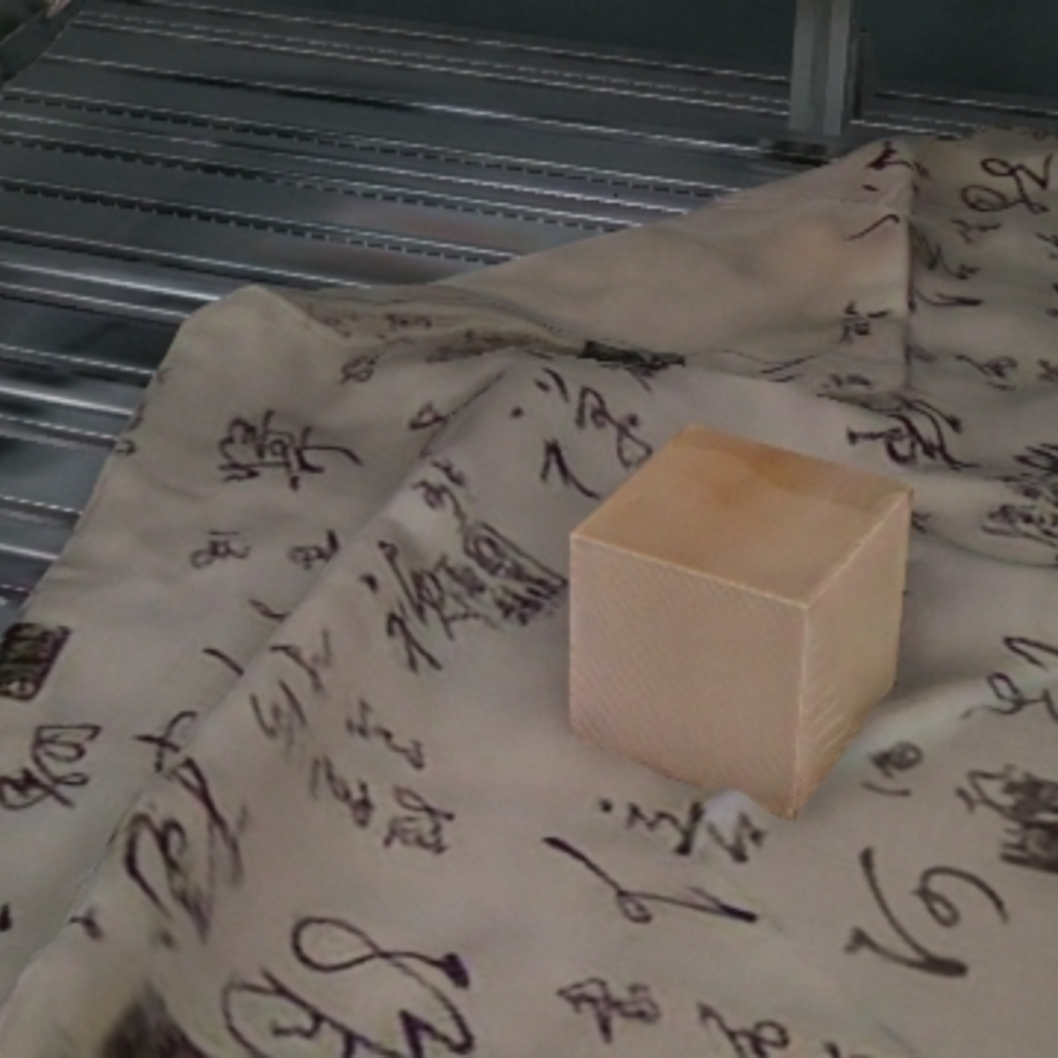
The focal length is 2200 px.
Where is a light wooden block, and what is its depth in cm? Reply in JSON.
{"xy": [689, 583], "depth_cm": 48.2}
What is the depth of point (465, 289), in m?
0.700
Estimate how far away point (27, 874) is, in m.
0.484
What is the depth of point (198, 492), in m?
0.622
